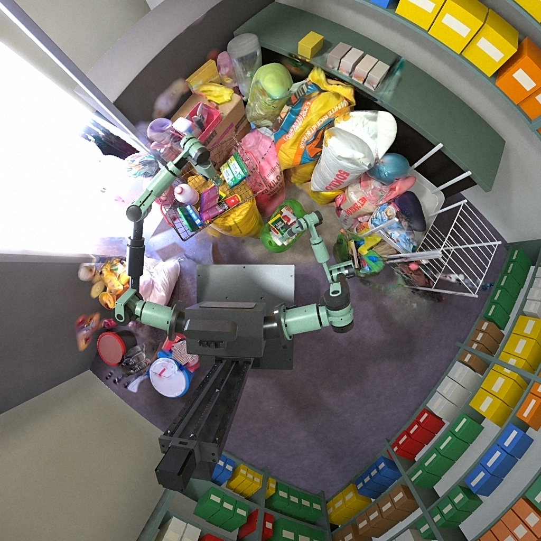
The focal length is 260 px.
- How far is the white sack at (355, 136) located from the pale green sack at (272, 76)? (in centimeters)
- approximately 44.5 cm
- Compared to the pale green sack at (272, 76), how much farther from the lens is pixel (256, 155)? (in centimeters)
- approximately 48.0 cm
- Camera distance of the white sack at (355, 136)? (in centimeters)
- approximately 102.4 cm
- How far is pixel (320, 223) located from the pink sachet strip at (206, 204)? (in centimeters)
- approximately 53.4 cm
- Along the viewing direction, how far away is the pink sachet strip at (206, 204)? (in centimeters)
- approximately 117.8 cm
